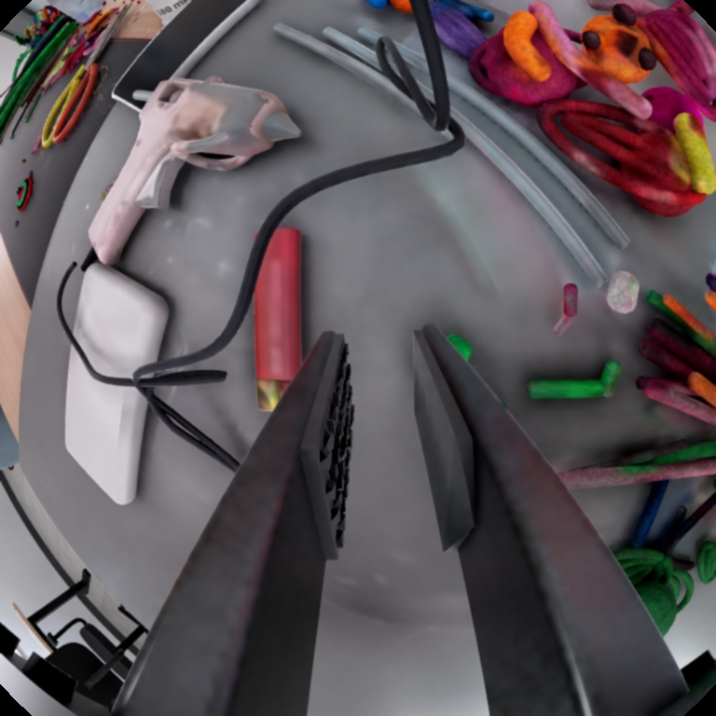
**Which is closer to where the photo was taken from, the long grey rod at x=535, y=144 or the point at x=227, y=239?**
the long grey rod at x=535, y=144

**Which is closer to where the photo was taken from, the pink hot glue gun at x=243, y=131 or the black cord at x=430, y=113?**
the black cord

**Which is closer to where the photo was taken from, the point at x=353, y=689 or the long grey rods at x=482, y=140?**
the long grey rods at x=482, y=140

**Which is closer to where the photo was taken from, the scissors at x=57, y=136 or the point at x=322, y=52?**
the point at x=322, y=52

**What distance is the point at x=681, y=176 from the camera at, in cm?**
7.0 centimeters

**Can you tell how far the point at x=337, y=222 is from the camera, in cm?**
13.7 centimeters

